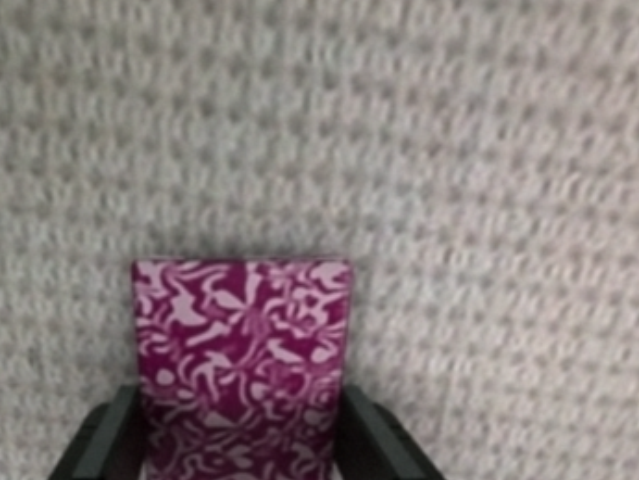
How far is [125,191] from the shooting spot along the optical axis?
0.09 metres

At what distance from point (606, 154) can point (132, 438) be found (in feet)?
0.48

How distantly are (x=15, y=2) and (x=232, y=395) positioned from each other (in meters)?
0.11

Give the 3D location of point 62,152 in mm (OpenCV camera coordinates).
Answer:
(-71, -24, 79)

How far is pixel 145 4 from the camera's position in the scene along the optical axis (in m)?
0.08

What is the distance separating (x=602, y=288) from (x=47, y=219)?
0.16 metres

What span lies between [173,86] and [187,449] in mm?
100

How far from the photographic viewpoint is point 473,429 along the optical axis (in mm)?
129

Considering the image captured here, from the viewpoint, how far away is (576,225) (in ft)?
0.41

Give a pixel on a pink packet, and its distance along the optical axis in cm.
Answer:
(225,341), 8.3 cm

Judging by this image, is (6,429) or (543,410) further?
(543,410)

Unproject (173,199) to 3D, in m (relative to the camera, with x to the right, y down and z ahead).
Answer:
(-0.044, -0.011, 0.090)

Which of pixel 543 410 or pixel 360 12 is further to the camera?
pixel 543 410

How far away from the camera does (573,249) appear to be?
0.416 feet

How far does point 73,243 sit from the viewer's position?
8.2 centimetres

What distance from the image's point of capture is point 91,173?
82mm

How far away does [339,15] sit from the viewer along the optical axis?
98mm
